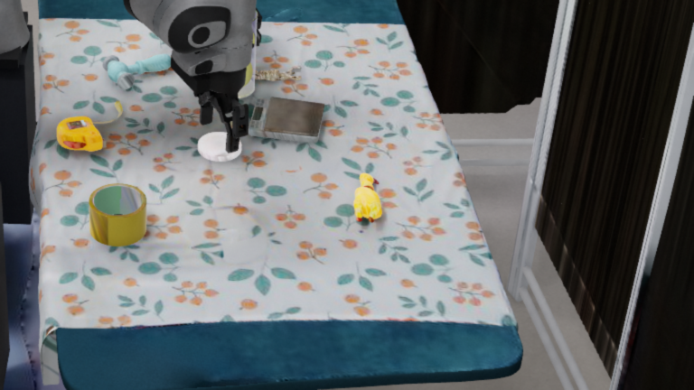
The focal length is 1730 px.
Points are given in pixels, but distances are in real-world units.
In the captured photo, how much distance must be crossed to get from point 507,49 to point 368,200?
124.9 cm

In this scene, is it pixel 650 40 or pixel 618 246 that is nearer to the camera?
pixel 650 40

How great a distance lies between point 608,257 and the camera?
3323 mm

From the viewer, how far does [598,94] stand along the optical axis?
130.55 inches

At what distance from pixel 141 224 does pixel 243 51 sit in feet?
1.09

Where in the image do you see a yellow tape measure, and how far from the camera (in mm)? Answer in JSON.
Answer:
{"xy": [79, 127], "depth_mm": 2967}

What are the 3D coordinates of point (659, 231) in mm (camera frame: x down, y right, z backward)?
(51, 434, -2400)

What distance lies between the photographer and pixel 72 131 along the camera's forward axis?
2958 mm

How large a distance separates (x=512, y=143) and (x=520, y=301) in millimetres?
484

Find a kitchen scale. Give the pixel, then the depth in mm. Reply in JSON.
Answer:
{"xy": [301, 127], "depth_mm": 3044}

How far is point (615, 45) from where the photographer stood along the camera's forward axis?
3215 mm

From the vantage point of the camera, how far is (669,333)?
2.45 m

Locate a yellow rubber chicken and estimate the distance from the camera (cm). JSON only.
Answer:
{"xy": [365, 208], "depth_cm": 286.5}

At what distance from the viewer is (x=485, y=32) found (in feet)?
13.07

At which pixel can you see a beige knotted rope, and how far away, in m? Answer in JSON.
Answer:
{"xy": [268, 74], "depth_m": 3.185}

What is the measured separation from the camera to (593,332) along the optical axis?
3.43 metres

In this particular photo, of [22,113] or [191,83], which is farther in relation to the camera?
[22,113]

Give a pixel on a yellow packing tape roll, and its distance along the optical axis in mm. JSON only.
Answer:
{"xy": [113, 200], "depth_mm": 2820}

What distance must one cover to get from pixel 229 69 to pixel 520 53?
4.362ft

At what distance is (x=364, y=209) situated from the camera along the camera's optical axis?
2.87m

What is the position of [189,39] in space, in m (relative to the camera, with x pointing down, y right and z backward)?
(-0.248, -0.251, -2.746)

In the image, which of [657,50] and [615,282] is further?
[615,282]
